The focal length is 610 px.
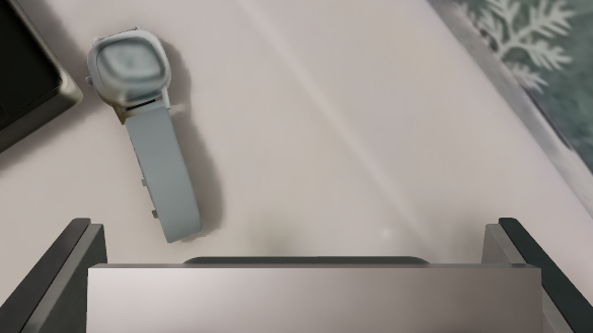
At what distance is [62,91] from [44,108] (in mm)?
13

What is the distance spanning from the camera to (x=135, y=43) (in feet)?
0.889

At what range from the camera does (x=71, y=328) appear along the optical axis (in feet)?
0.408

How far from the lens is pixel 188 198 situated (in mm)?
256

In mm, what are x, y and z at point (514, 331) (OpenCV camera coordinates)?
(13, 10, 37)

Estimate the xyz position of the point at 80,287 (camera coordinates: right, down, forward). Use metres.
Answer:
(-0.045, 0.025, 0.129)

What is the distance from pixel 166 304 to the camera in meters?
0.037

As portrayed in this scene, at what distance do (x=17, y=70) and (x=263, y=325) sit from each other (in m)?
0.243

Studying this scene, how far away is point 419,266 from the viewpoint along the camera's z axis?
1.49 inches

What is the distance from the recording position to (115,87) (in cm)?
26.4

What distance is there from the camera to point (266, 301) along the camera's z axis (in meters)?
0.037

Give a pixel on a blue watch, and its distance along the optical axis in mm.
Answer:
[110,61], 267 mm

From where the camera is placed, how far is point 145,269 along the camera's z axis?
0.037 metres
